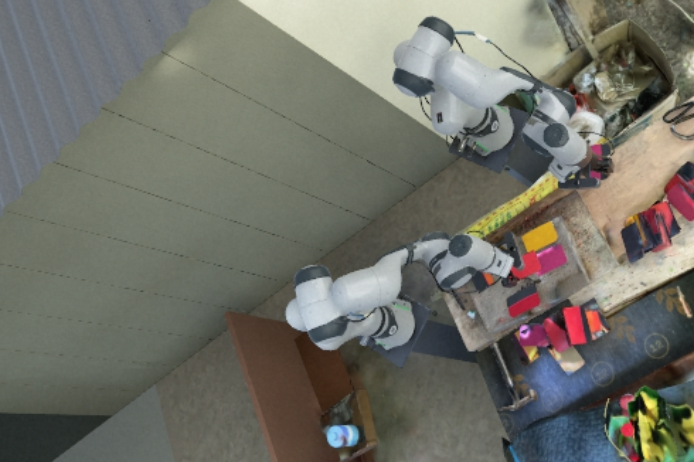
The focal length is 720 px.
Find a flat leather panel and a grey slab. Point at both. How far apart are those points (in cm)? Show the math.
Flat leather panel: pixel (551, 326), depth ≈ 228.8 cm
Grey slab: pixel (519, 224), depth ≈ 244.6 cm
Offset across the image ≈ 33.9 cm
Depth offset = 244.6 - 228.8 = 15.8 cm
Total distance = √(offset across the image² + depth offset²) = √(33.9² + 15.8²) = 37.4 cm
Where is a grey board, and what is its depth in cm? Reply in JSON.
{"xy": [554, 285], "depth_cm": 230.4}
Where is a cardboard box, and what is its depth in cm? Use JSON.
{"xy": [363, 417], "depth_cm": 313.0}
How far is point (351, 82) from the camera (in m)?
2.830
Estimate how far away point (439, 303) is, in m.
3.435
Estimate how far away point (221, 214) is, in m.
3.191
